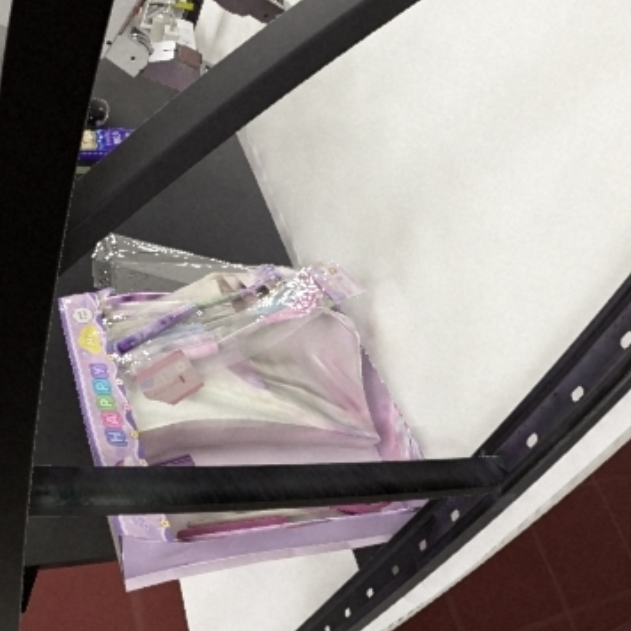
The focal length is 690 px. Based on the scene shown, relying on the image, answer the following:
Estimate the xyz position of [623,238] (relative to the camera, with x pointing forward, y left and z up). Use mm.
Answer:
(473, -225, 58)

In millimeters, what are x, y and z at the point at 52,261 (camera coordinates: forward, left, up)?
(227, 91, 20)

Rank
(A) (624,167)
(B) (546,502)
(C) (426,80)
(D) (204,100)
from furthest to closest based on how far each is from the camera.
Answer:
(C) (426,80), (B) (546,502), (A) (624,167), (D) (204,100)

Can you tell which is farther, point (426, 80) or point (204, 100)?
point (426, 80)

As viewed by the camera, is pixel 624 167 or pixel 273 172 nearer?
pixel 624 167

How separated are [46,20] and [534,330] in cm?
46.7

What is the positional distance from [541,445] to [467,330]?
16.5 centimetres

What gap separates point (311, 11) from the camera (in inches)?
8.47

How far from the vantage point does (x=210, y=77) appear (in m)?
0.23

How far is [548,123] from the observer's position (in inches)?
21.46

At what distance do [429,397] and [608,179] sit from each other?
0.28m

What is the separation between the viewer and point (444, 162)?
673mm

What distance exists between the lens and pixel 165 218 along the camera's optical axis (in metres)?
0.88

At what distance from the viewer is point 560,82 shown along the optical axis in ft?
1.75

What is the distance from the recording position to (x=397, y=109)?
75.1cm

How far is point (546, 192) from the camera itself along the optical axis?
1.789ft

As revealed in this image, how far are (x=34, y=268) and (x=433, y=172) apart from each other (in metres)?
0.53

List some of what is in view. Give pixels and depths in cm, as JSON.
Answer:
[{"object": "packed pink back scratcher", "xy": [302, 305], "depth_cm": 68.5}]
